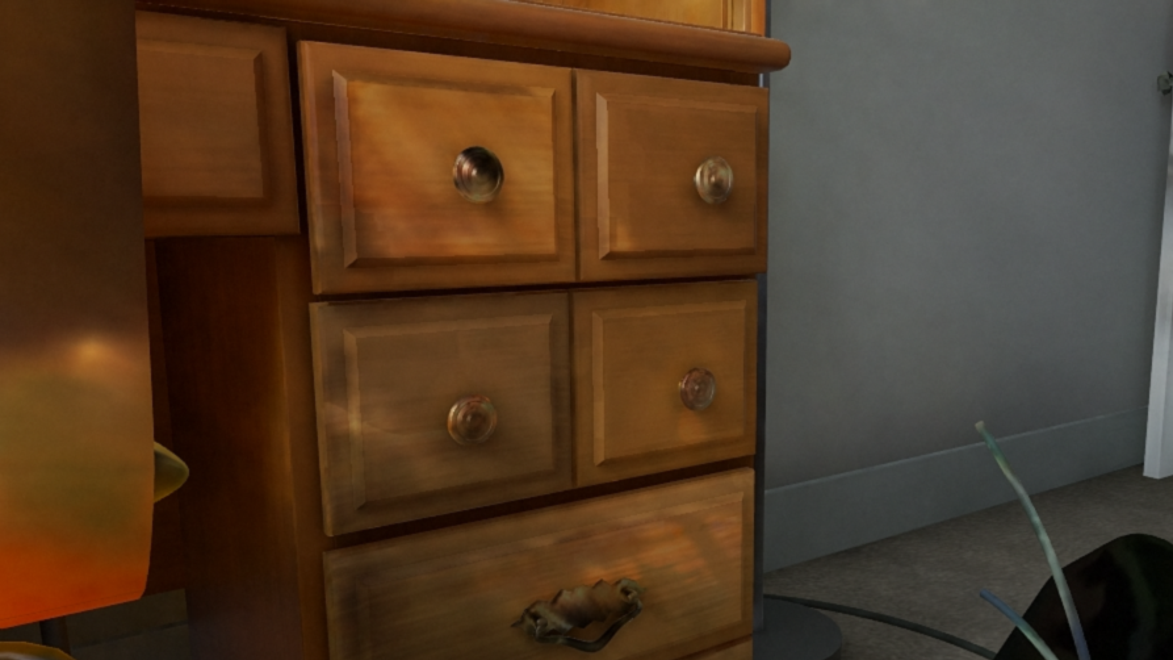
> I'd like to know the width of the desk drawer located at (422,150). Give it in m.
0.140
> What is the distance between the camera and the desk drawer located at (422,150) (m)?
0.569
